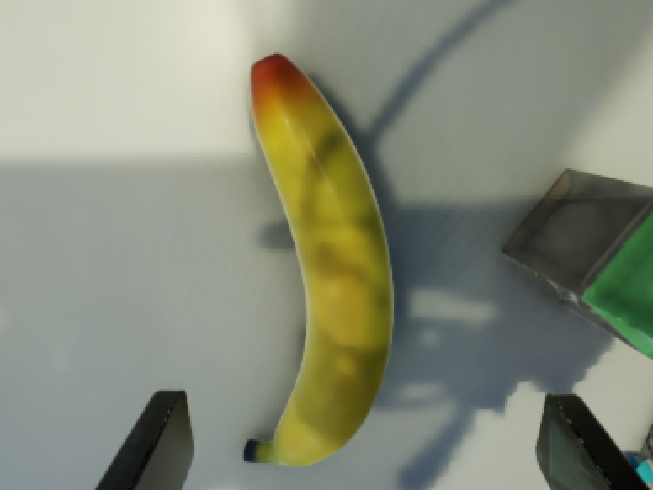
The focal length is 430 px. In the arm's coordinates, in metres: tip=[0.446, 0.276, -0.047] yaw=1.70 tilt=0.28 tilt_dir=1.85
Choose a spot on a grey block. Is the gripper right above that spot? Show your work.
Grey block: at (562, 243)
Spot straight below the gripper: (320, 300)
Gap right in the image: about 0.113 m
Gap up in the image: about 0.010 m
Image right, in the arm's axes = (cos(yaw), sin(yaw)) = (cos(1.70), sin(1.70)) = (-0.129, 0.992)
Image up, in the arm's axes = (-sin(yaw), cos(yaw)) = (-0.992, -0.129)
Move = gap right * image right + gap up * image up = 0.113 * (-0.129, 0.992) + 0.010 * (-0.992, -0.129) = (-0.024, 0.111) m
Target = tip + move = (0.446, 0.276) + (-0.024, 0.111) = (0.422, 0.387) m
Length of the move = sqrt((-0.024)^2 + 0.111^2) = 0.114 m
Lined up (within 0.02 m)? 0.114 >= 0.02, so no
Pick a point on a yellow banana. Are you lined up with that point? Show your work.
Yellow banana: at (344, 248)
Spot straight below the gripper: (320, 300)
Gap right in the image: about 0.008 m
Gap up in the image: about 0.022 m
Image right, in the arm's axes = (cos(yaw), sin(yaw)) = (cos(1.70), sin(1.70)) = (-0.129, 0.992)
Image up, in the arm's axes = (-sin(yaw), cos(yaw)) = (-0.992, -0.129)
Move = gap right * image right + gap up * image up = 0.008 * (-0.129, 0.992) + 0.022 * (-0.992, -0.129) = (-0.023, 0.005) m
Target = tip + move = (0.446, 0.276) + (-0.023, 0.005) = (0.423, 0.281) m
Length of the move = sqrt((-0.023)^2 + 0.005^2) = 0.024 m
Lined up (within 0.02 m)? 0.024 >= 0.02, so no
